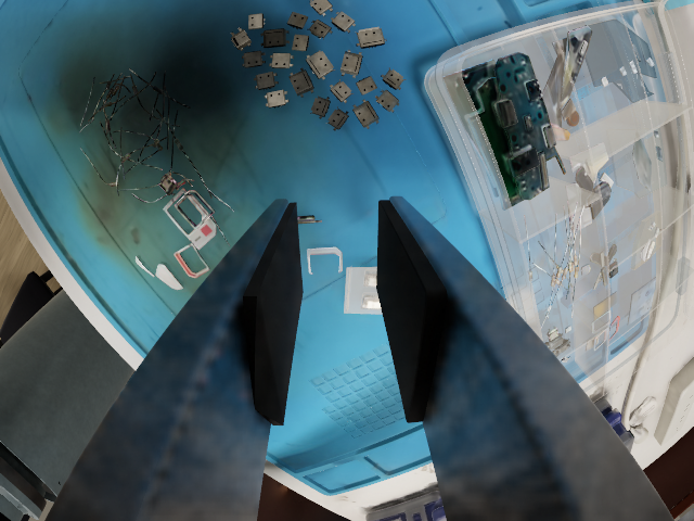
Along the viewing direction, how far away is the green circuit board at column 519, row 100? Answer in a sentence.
Its depth is about 86 millimeters.
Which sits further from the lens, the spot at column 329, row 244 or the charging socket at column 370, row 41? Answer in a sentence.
The spot at column 329, row 244 is further away.
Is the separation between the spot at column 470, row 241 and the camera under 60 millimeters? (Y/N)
N
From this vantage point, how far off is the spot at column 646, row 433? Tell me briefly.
Looks like 239 millimeters.
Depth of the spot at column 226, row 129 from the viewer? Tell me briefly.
Depth: 116 millimeters.
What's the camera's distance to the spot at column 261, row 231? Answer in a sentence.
It's about 63 millimeters away.
